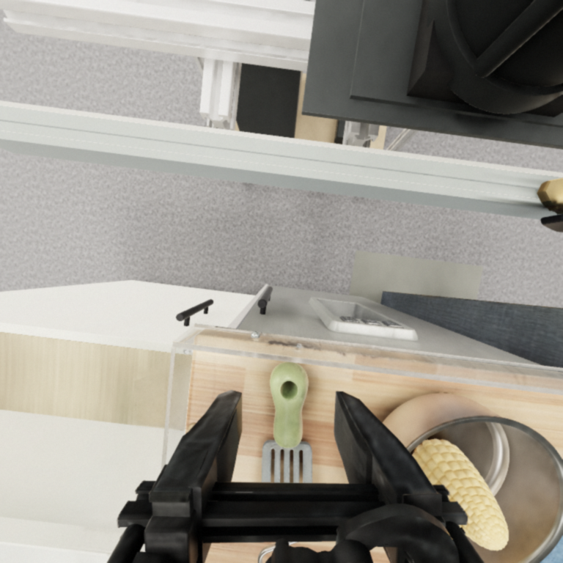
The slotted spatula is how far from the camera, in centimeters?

11.0

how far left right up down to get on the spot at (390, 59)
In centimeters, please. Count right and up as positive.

[+5.7, +19.0]

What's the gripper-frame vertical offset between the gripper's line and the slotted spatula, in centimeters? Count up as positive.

+1.3

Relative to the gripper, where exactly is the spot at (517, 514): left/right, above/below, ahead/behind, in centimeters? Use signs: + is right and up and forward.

[+13.7, -7.1, +0.7]

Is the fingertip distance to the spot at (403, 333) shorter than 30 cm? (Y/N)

Y

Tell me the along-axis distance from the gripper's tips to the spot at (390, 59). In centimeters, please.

2.0

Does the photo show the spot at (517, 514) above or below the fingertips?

below

